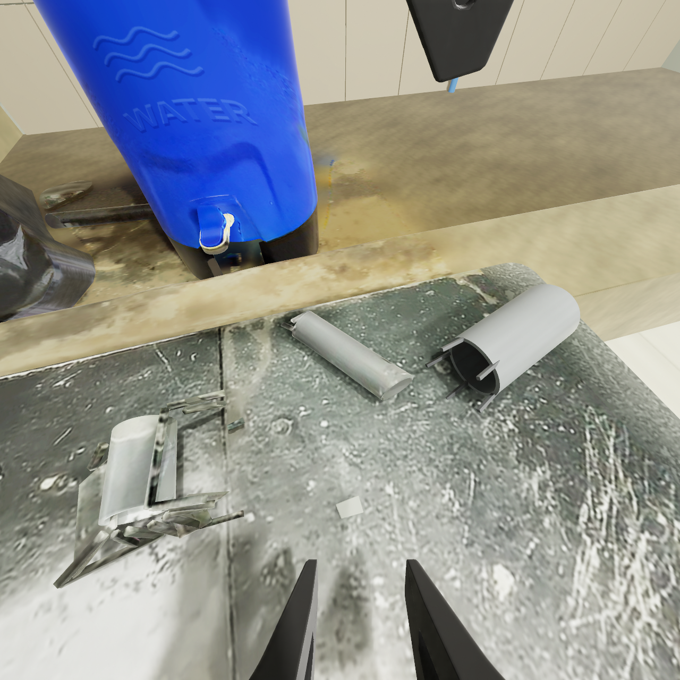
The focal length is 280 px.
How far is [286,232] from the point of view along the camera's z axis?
41.5 cm

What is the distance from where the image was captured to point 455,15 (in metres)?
0.075

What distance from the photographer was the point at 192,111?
273 millimetres

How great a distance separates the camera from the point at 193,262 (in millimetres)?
443

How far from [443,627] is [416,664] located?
2.8 centimetres

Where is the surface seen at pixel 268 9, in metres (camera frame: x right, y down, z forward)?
(-0.067, -0.309, 0.263)

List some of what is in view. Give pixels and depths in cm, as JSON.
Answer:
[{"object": "dark pipe", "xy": [92, 214], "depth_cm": 56.2}]

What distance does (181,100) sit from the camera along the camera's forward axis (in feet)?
0.872

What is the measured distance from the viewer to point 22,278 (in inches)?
14.41

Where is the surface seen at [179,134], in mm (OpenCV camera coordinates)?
(-162, -208, 286)

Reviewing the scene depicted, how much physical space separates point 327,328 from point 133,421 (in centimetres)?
10.2

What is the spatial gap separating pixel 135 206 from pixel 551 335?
72.5cm

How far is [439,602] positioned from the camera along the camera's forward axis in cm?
6.8

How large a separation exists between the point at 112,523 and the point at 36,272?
441 millimetres

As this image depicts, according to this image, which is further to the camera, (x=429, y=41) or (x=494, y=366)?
(x=494, y=366)

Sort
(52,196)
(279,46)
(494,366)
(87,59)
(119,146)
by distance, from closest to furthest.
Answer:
(494,366) → (87,59) → (279,46) → (119,146) → (52,196)

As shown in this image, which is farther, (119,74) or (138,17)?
(119,74)

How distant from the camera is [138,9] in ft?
0.724
